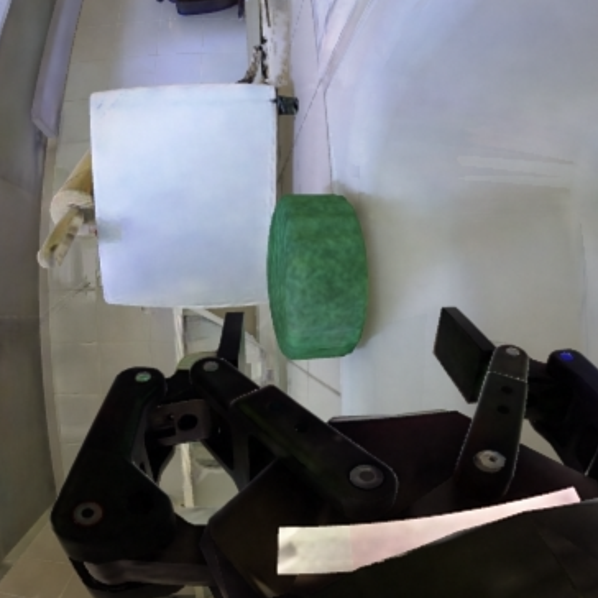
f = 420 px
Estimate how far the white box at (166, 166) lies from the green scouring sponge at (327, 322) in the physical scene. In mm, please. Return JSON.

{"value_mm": 257}

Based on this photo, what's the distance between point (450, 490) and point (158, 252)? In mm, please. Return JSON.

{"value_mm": 380}

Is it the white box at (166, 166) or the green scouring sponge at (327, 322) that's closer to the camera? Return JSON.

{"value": "green scouring sponge"}

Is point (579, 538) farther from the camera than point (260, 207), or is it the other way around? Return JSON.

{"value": "point (260, 207)"}

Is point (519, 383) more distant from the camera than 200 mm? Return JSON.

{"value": false}

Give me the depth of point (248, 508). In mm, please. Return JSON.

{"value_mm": 70}

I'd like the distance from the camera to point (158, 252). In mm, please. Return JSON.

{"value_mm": 402}

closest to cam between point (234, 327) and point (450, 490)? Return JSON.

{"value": "point (450, 490)"}

